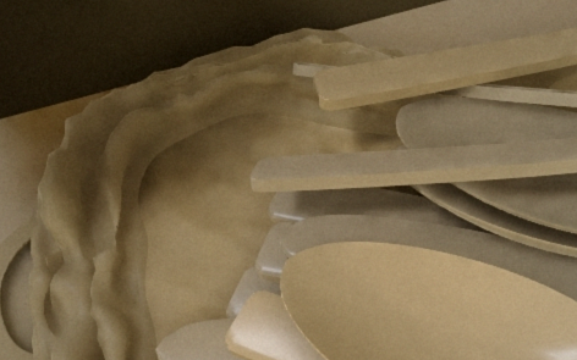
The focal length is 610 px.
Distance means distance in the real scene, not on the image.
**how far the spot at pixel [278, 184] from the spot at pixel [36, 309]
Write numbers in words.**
fifty-six millimetres

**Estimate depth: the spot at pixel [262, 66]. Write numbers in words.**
one hundred forty-seven millimetres

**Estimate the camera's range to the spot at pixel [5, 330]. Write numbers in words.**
one hundred twenty-six millimetres

